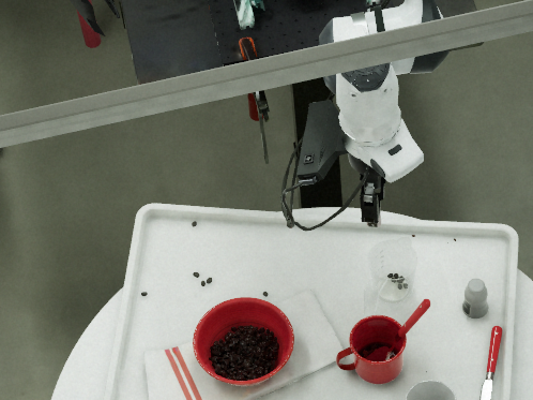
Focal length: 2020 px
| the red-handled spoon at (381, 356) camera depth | 11 ft. |
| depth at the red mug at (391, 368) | 11 ft. |
